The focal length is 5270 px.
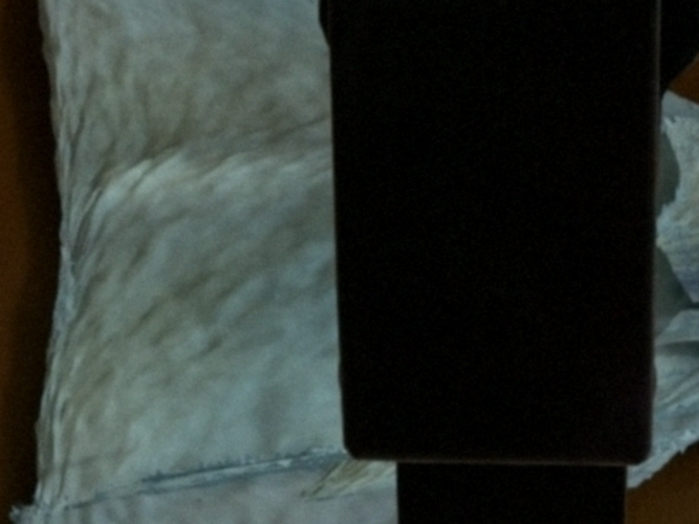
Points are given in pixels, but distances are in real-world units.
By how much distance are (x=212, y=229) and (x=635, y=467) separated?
0.246 ft

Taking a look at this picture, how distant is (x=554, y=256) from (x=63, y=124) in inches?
12.07

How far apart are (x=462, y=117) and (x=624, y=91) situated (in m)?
0.01

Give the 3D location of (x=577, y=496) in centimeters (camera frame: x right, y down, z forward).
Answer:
(2.2, 2.2, 50.5)

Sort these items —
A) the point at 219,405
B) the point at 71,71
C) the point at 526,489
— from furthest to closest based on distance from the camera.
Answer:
1. the point at 71,71
2. the point at 219,405
3. the point at 526,489

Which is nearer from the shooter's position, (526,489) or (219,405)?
(526,489)

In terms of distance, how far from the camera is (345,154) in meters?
0.44

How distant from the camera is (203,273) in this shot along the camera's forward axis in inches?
28.48

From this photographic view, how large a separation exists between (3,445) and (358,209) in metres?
0.28

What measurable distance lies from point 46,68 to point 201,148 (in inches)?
1.32

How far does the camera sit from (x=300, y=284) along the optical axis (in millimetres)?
719

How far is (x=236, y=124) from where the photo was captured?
29.18 inches

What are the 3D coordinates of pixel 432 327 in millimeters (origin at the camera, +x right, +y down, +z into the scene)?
(7, 6, 449)

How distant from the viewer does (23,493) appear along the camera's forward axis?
706 millimetres

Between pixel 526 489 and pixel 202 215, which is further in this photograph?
pixel 202 215

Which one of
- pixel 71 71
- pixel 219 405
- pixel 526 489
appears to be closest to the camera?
pixel 526 489

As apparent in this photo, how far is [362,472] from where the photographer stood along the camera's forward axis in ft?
2.28

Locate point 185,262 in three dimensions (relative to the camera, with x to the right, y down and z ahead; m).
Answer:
(-0.023, 0.000, 0.725)

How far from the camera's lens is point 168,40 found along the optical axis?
753mm

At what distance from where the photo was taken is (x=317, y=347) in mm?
712

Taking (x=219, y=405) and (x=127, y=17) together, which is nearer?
(x=219, y=405)

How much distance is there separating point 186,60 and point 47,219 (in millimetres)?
32

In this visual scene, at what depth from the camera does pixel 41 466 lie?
70.2cm
